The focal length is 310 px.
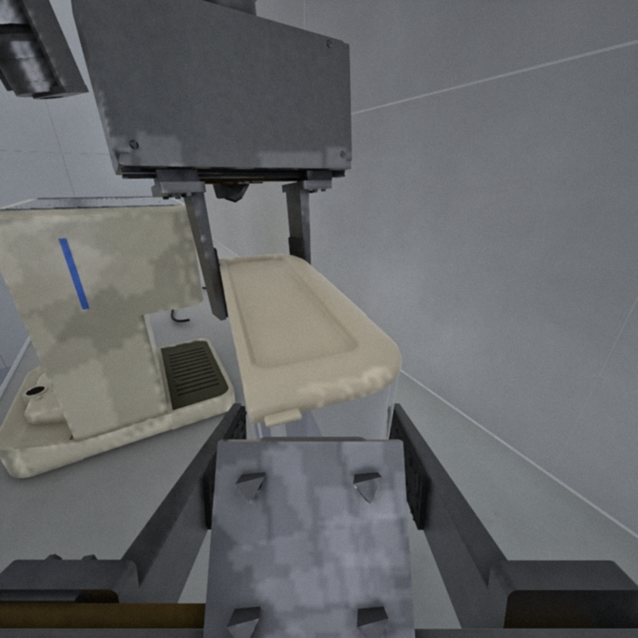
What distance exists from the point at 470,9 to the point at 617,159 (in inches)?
9.12

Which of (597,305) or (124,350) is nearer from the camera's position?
(597,305)

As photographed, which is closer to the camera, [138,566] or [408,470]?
[138,566]

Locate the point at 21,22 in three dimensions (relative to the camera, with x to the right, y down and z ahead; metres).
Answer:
(-0.300, -0.299, 0.308)

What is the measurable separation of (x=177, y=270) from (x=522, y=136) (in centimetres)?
39.3

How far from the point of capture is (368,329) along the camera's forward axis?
139 mm

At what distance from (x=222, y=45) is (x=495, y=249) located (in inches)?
13.01

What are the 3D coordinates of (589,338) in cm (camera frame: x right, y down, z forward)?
(26.5, 1.9, 29.9)

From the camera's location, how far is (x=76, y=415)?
0.350 meters

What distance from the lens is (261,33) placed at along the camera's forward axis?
187mm

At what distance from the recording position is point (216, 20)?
0.173 m

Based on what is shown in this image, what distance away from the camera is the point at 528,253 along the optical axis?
33.1cm

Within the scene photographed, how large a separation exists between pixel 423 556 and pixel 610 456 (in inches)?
8.36

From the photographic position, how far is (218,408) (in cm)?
43.6

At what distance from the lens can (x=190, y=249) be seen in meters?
0.350

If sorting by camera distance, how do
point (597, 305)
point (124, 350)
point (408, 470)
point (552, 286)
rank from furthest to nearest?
1. point (124, 350)
2. point (552, 286)
3. point (597, 305)
4. point (408, 470)

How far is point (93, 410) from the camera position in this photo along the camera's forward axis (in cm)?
35.8
